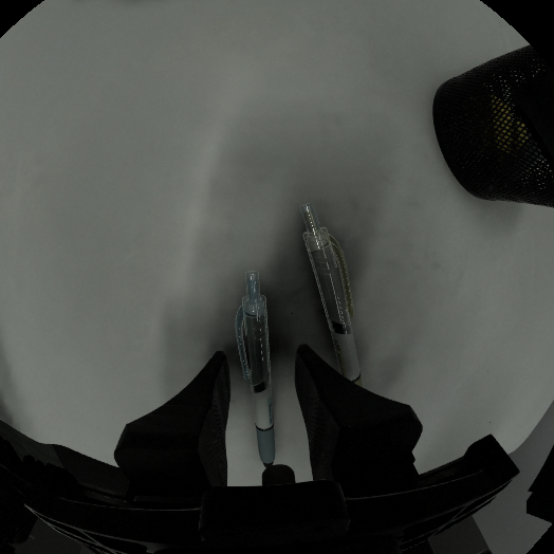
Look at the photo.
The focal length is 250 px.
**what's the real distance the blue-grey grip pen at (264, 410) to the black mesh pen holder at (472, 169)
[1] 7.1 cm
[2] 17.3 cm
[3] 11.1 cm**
[2]

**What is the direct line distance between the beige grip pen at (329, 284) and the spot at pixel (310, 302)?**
1.8 cm.

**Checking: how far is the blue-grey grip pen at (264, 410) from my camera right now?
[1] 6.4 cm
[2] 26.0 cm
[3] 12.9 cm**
[3]

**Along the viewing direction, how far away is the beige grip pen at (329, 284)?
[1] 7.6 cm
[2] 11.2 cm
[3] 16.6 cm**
[2]

